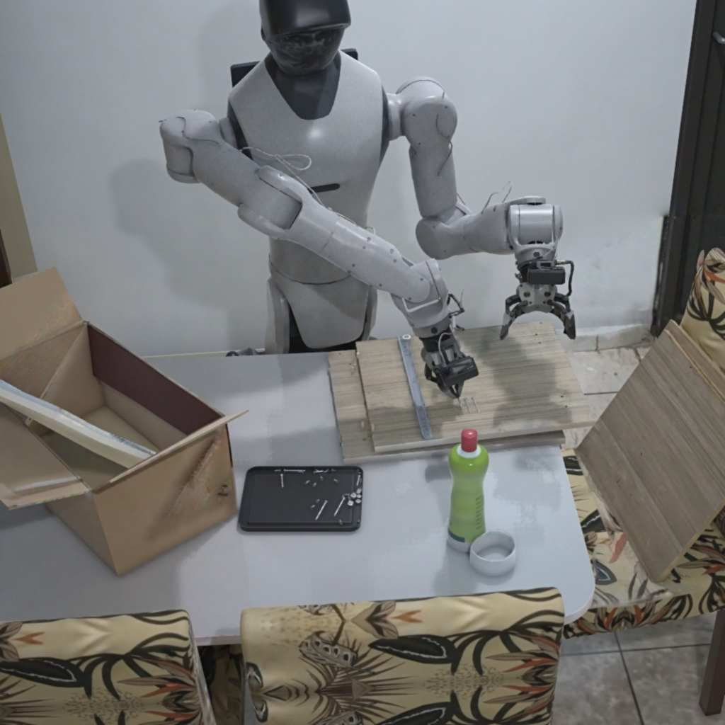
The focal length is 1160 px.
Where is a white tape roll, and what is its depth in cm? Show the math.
Position in the image: (489, 568)
Endpoints: (470, 552), (515, 552)
Size in the image = 515 − 470 = 45 px
Actual size ≈ 7.7 cm
Depth = focal length × actual size / size in the image = 1160 × 7.7 / 45 = 198.5 cm
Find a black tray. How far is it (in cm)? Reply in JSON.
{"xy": [293, 503], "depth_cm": 213.9}
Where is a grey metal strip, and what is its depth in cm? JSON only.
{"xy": [406, 362], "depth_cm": 244.5}
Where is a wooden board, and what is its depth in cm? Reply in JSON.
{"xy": [673, 475], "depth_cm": 235.0}
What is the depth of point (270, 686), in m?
1.705
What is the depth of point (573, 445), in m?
3.435
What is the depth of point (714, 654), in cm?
252.8
